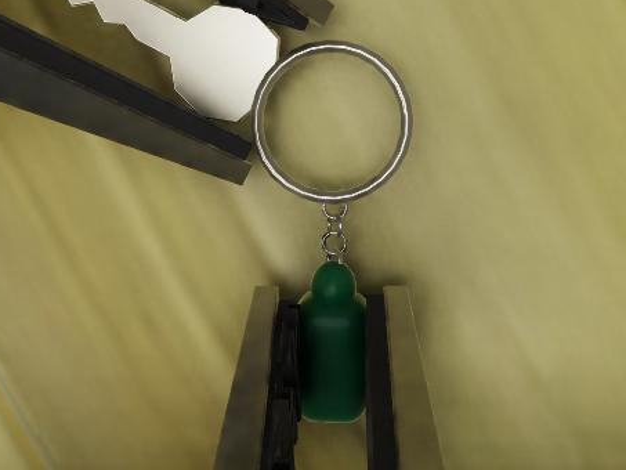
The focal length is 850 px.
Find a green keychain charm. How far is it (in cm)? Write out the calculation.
Pixel: (333, 378)
Edges: (330, 422), (334, 211)
Span in pixels = √((334 - 330)² + (422 - 211)²) = 211 px
Physical span ≈ 3.6 cm
Distance = focal length · physical span / span in pixels = 850 · 3.6 / 211 = 14.5 cm
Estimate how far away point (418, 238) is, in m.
0.154
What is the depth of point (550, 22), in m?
0.151
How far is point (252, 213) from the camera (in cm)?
15.4
